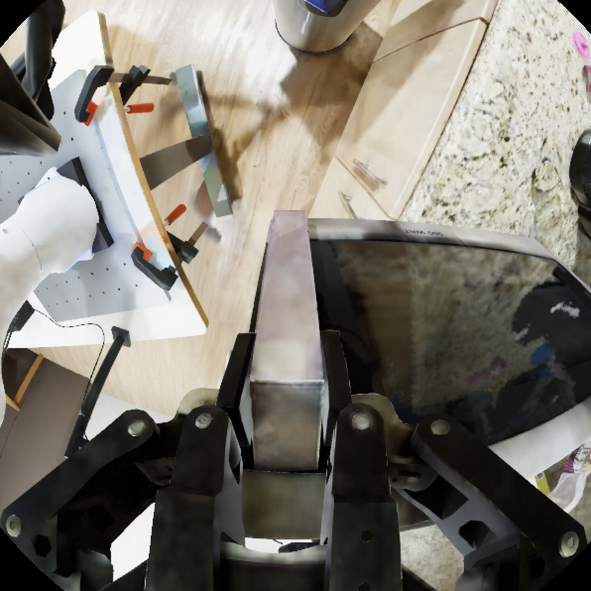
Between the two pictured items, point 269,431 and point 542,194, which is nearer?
point 269,431

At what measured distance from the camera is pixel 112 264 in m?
0.425

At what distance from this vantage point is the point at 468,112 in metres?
0.206

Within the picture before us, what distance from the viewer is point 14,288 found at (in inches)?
7.55

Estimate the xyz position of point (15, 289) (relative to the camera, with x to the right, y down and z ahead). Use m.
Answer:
(-0.343, -0.004, 0.194)

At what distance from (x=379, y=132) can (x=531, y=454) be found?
2.105 feet

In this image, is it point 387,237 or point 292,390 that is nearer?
point 292,390

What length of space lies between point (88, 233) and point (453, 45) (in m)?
0.698

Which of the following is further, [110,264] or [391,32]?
[391,32]

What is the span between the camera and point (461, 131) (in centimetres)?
22.1

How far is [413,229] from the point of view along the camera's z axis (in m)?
0.246

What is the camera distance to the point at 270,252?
139 mm

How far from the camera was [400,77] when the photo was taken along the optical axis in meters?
0.440

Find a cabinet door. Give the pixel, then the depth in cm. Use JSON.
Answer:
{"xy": [427, 88], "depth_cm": 32.6}

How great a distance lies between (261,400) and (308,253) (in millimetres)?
83

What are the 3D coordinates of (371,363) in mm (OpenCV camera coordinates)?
(37, 34, 124)

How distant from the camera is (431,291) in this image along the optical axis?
0.553 feet

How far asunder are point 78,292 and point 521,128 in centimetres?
85.3
